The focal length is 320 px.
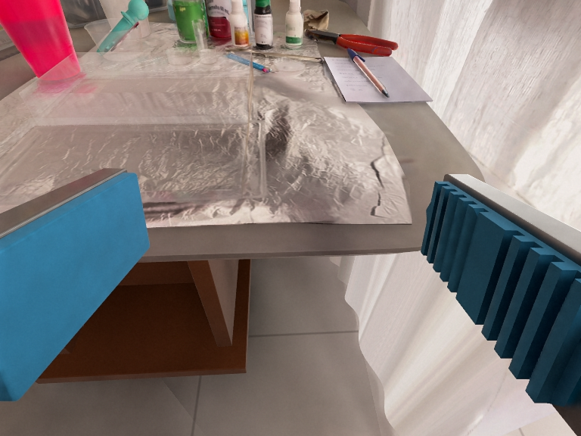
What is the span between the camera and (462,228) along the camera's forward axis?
6.5 cm

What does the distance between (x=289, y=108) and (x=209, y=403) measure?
789 millimetres

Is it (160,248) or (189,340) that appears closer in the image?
(160,248)

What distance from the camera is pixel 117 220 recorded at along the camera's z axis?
7.0 centimetres

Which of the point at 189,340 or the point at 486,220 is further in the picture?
the point at 189,340

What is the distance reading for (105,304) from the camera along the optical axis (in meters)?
0.958

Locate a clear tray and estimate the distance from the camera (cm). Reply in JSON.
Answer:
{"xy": [222, 88], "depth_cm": 34.8}

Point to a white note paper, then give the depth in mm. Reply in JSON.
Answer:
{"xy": [397, 88], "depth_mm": 354}

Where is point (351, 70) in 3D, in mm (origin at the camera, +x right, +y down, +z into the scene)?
(75, -182, 390)

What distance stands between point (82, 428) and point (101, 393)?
0.252 ft

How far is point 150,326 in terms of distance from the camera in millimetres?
910

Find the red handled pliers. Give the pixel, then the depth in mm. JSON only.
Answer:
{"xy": [312, 35], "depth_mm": 472}

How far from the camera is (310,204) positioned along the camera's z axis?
0.217 m

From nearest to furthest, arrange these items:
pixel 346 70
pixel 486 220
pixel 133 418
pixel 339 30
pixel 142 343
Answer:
pixel 486 220 < pixel 346 70 < pixel 339 30 < pixel 133 418 < pixel 142 343

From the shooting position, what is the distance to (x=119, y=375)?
82.0 centimetres

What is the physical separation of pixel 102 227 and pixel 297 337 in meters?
0.939

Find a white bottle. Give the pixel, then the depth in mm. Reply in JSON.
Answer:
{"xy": [294, 27], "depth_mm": 440}

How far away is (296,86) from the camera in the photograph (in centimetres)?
35.8

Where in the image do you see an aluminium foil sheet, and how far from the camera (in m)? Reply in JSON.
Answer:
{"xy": [315, 155], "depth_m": 0.260}

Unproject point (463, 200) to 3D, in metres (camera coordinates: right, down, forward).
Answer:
(0.036, -0.004, 0.065)

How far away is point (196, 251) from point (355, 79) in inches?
11.48

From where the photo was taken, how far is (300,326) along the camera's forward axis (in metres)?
0.957
